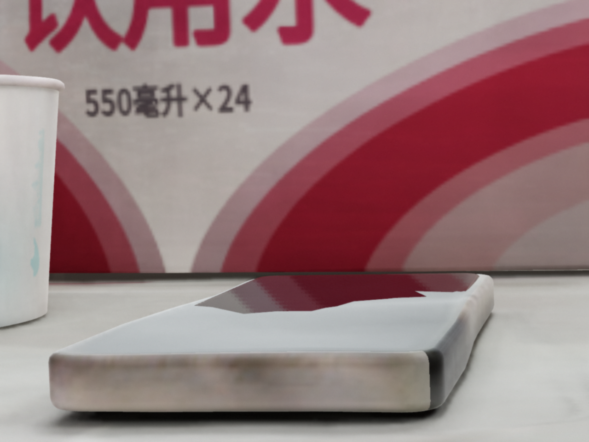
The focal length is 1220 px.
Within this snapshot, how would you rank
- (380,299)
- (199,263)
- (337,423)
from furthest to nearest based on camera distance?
(199,263) > (380,299) > (337,423)

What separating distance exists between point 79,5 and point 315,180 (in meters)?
0.134

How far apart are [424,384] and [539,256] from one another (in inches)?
10.75

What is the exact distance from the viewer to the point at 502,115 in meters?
0.489

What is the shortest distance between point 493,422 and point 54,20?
37.7cm

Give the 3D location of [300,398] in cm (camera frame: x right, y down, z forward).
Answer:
(0.1, 3.3, 22.7)

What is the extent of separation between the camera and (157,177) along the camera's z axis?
0.533 metres

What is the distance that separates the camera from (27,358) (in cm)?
32.5

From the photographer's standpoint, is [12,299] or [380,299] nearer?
[380,299]

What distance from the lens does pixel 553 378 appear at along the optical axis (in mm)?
257

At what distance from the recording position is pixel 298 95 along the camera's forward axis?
1.685 ft

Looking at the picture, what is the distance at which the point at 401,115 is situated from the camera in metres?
0.501

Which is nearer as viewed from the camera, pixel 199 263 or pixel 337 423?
pixel 337 423

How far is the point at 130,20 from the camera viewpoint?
1.751 feet

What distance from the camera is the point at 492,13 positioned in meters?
0.490

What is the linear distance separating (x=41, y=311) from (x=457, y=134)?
188 millimetres

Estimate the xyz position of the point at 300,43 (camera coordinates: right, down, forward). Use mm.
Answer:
(3, -75, 513)
